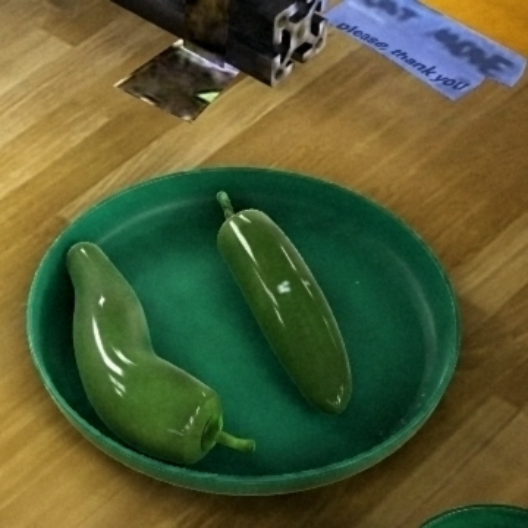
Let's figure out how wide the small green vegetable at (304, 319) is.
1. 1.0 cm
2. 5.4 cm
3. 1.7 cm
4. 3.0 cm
4
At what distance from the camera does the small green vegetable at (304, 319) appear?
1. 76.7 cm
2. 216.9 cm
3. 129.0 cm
1
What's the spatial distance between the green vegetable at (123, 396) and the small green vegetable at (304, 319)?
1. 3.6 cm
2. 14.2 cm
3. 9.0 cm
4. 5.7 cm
3
